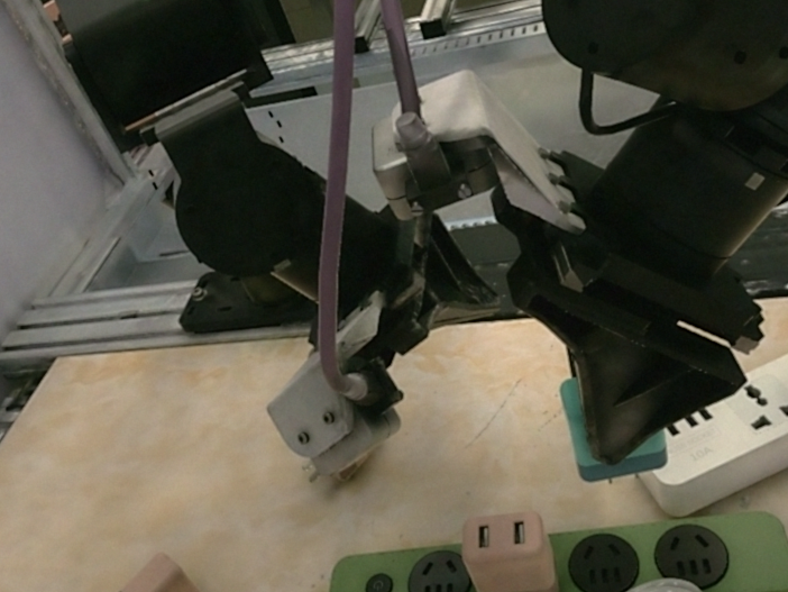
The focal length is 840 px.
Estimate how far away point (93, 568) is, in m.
0.583
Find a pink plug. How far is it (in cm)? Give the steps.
Position in the image: (519, 568)
Endpoints: (465, 564), (553, 554)
Size in the image = √((553 − 465)² + (564 − 554)²) = 89 px
Physical size ≈ 4.7 cm
Depth = focal length × physical size ÷ size in the image = 840 × 4.7 ÷ 89 = 44.4 cm
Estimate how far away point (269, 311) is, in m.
0.723
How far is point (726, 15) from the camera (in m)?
0.213
